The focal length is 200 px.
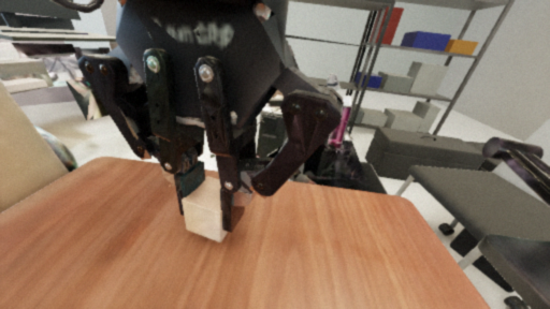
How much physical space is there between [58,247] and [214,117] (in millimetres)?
140

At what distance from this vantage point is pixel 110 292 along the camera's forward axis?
10.8cm

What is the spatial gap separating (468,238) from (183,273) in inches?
55.07

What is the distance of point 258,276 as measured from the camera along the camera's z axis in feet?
0.41

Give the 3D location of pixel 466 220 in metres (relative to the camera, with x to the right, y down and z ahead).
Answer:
(0.638, 0.220, 0.654)

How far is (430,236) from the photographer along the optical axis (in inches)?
6.61

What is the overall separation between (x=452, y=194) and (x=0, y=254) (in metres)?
1.05

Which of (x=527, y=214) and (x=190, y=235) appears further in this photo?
(x=527, y=214)

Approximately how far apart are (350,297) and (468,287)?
0.09 m

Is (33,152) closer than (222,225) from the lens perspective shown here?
No

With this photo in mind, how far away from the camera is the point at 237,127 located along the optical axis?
97 mm

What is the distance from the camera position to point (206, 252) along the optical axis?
0.439 feet

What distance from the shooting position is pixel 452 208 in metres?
0.70

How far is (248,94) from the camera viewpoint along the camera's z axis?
8.4cm

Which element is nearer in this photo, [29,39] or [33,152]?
[33,152]

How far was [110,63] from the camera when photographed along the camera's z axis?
9.5 centimetres

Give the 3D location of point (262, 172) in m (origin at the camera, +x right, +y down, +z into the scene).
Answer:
(-0.006, 0.009, 0.096)

